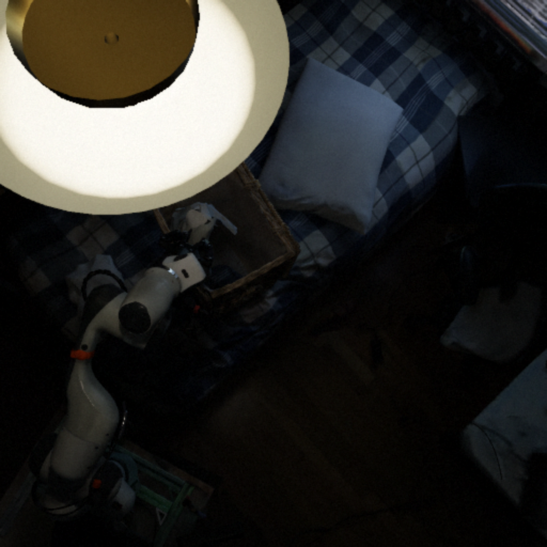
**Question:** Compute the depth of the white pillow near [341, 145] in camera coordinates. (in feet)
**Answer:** 7.7 feet.

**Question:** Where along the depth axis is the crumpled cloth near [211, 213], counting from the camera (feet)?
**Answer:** 5.0 feet.

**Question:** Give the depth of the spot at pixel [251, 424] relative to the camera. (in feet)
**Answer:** 9.3 feet.

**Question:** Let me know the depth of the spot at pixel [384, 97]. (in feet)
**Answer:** 8.0 feet.

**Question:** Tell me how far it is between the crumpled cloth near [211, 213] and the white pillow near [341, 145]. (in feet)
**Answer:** 3.2 feet.

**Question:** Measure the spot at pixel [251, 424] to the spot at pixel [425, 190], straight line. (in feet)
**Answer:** 4.4 feet.

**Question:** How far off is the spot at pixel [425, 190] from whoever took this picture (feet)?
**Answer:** 8.5 feet.

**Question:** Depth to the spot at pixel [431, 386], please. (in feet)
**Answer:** 9.6 feet.

